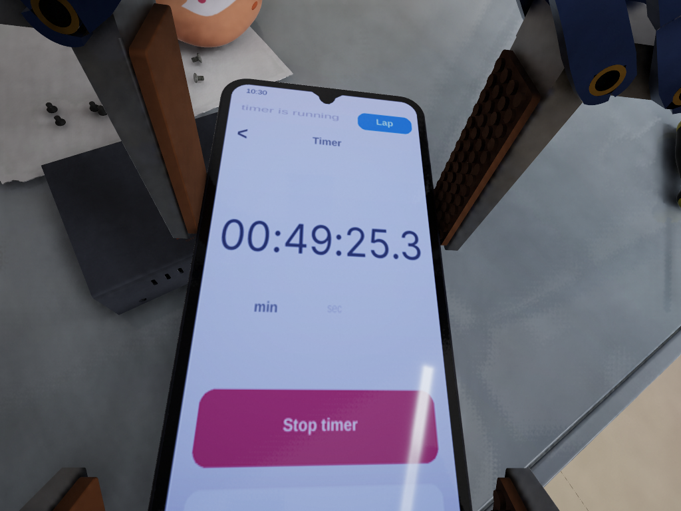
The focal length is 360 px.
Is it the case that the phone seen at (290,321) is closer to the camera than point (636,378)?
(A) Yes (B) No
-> A
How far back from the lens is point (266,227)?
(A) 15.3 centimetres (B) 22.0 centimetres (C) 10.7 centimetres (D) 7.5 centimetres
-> C
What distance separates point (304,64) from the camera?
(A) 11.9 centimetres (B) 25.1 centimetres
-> B
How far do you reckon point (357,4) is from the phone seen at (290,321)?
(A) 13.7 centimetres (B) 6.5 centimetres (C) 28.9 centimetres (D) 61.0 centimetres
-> C
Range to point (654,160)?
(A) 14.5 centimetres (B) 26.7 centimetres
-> B
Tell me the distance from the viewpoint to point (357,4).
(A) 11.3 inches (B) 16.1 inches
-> A
